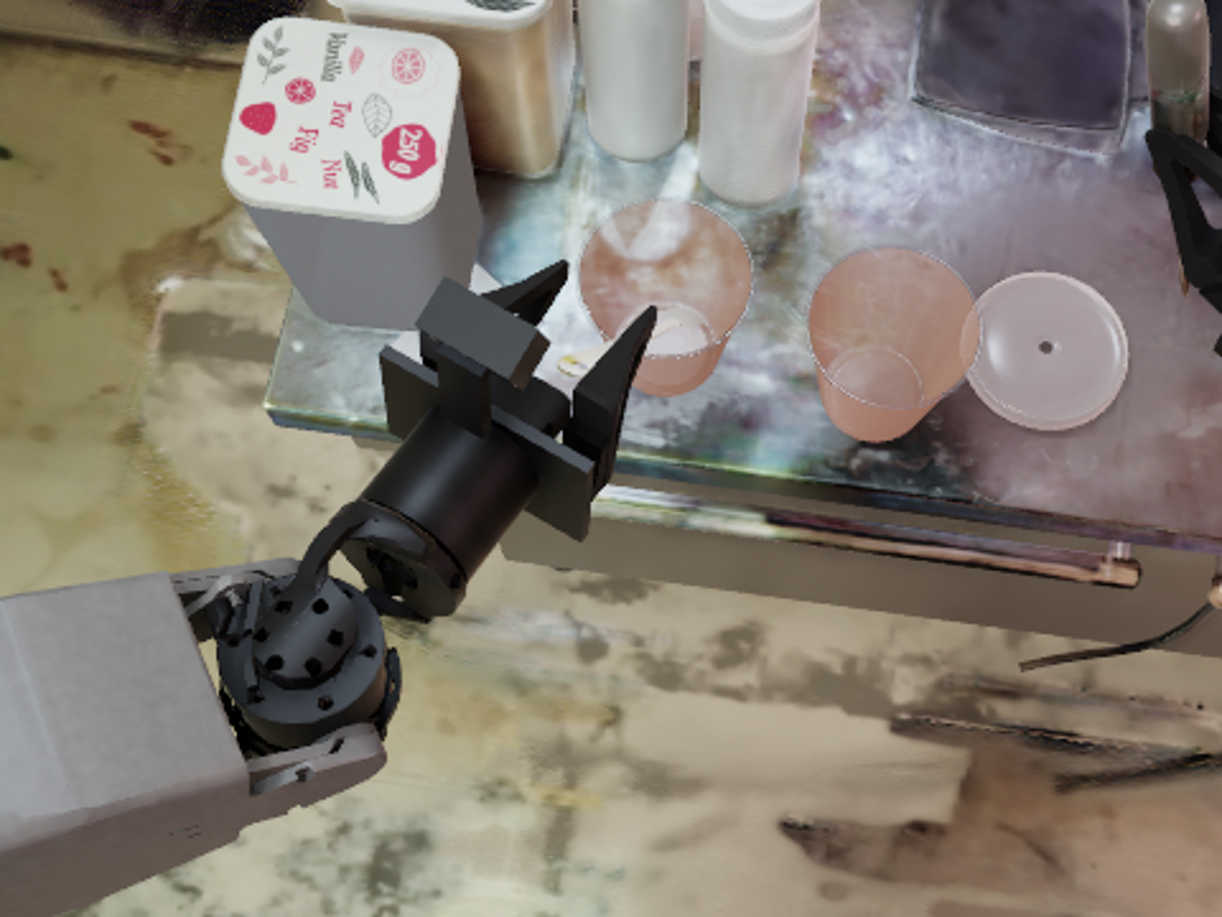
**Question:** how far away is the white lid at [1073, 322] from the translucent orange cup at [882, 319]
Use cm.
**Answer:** 11.8 cm or so.

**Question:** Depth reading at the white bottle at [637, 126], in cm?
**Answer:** 93.7 cm or so.

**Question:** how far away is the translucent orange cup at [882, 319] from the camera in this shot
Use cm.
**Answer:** It's 92.6 cm away.

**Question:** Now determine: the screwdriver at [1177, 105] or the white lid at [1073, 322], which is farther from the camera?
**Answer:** That would be the white lid.

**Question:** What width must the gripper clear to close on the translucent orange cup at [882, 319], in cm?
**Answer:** Roughly 9.8 cm.

